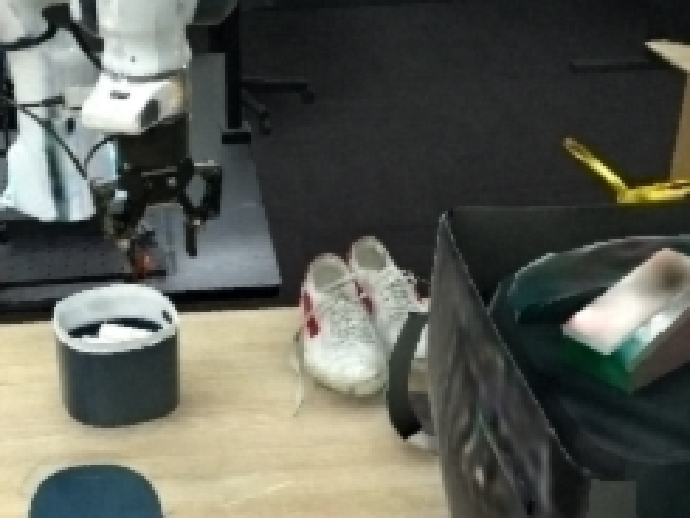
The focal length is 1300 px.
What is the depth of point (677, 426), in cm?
89.1
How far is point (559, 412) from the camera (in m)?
0.930
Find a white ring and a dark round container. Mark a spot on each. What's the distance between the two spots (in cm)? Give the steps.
White ring: at (153, 308), depth ~ 147.8 cm
Dark round container: at (128, 375), depth ~ 138.8 cm
Offset in the image plane ~ 8.3 cm
Depth offset = 147.8 - 138.8 = 9.0 cm
Total distance = sqrt(offset in the image plane**2 + depth offset**2) = sqrt(8.3**2 + 9.0**2) = 12.2 cm
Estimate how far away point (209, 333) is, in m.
1.596
